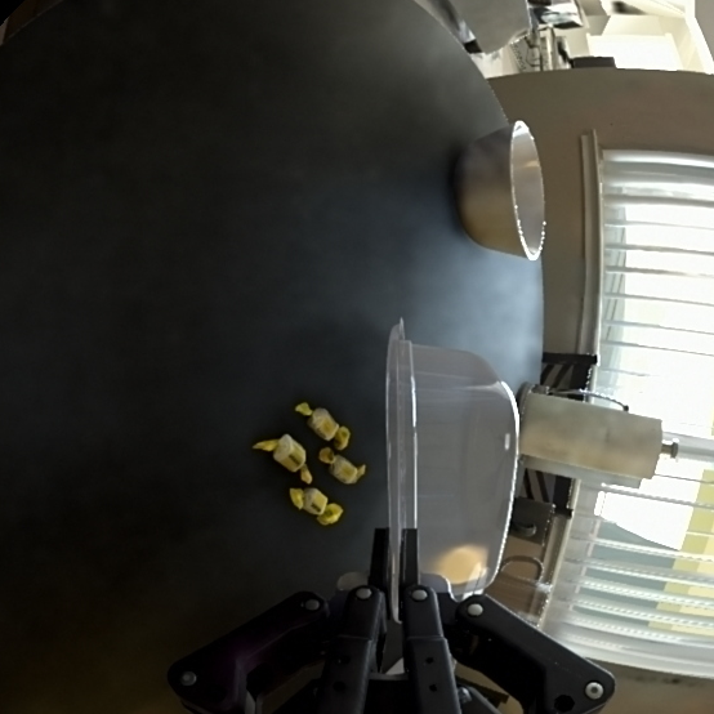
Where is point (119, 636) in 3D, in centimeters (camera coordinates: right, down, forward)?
(-13.4, 14.0, 13.4)

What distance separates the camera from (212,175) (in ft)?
0.567

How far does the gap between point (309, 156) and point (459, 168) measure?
19.7cm

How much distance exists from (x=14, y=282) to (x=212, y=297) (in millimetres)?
100

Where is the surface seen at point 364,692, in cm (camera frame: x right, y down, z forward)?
(-0.1, 8.2, 6.7)

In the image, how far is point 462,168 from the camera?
0.346 metres

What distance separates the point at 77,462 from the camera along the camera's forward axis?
131mm

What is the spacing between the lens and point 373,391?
0.303 m

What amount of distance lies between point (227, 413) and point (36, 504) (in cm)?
11.2

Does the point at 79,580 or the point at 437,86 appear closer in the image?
the point at 79,580

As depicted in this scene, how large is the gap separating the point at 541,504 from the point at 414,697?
0.713 m

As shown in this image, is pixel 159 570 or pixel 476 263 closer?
pixel 159 570

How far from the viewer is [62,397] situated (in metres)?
0.127

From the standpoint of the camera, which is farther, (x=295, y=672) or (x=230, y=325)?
(x=230, y=325)

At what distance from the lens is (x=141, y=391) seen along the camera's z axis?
0.516ft

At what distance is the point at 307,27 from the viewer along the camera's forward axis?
0.640ft

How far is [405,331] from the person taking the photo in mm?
333
